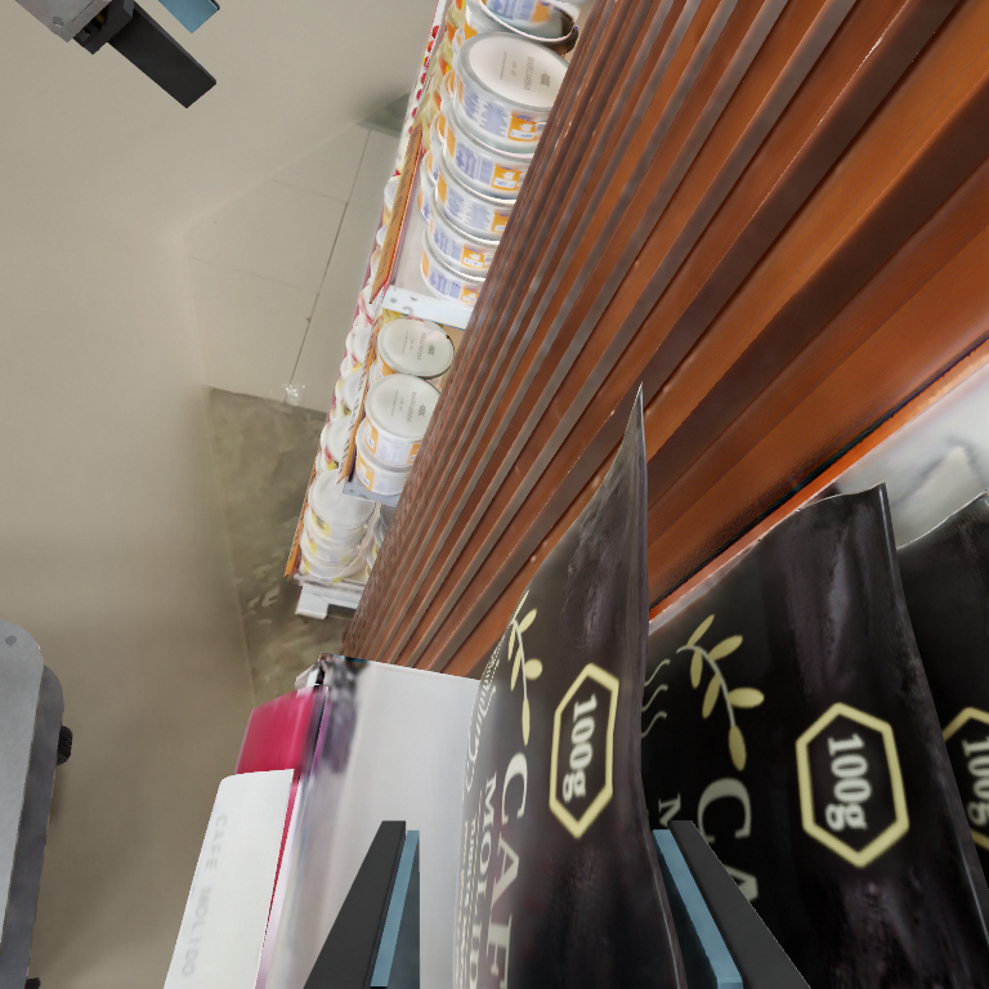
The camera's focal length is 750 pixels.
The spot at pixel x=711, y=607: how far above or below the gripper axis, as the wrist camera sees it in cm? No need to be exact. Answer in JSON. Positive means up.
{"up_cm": 4}
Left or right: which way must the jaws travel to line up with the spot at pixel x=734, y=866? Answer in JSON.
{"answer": "right"}
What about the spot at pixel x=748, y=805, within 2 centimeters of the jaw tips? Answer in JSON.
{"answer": false}
